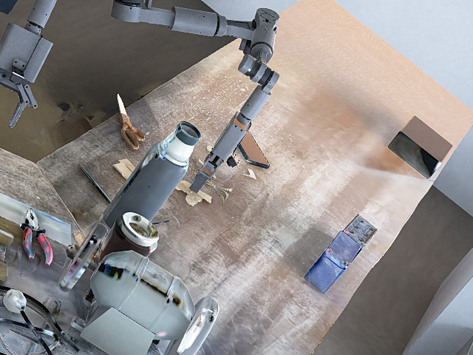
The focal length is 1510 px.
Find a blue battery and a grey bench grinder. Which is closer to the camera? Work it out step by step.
Blue battery: pixel (317, 274), depth ~ 370.7 cm
Grey bench grinder: pixel (134, 302), depth ~ 294.8 cm
Compare the depths: 294.8 < 370.7
Closer: grey bench grinder
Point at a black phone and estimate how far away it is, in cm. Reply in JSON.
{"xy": [248, 149], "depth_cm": 409.7}
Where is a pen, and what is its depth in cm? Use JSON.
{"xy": [99, 189], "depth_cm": 345.5}
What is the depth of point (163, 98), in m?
4.060
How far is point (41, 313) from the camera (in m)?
2.964
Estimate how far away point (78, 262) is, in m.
2.918
